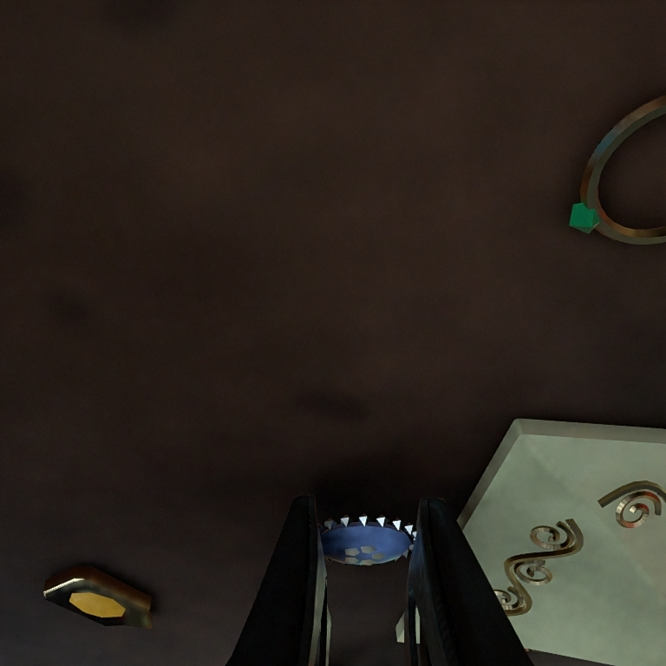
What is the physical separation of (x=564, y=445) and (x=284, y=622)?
0.050 m

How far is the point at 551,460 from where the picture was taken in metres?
0.109

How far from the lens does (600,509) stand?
0.371ft

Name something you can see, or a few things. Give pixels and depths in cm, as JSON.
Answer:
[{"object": "blue oval cameo pendant", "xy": [350, 537], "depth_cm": 11.2}, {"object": "gold ring", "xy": [588, 210], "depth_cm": 7.8}]

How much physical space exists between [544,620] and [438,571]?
53 mm

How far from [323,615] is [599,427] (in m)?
0.052

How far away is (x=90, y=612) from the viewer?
13.8 centimetres

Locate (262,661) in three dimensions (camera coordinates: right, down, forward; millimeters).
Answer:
(-8, 37, 81)

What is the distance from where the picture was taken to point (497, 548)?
0.413ft

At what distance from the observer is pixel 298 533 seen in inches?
4.08

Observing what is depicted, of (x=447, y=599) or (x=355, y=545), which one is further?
(x=355, y=545)

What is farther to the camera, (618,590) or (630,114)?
(618,590)

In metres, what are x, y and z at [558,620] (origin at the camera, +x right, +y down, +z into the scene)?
(0.043, 0.055, 0.135)

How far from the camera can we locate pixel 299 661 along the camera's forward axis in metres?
0.080

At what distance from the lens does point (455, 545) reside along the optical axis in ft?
0.334

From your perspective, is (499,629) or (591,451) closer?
(499,629)

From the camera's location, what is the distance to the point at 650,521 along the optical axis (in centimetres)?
11.5
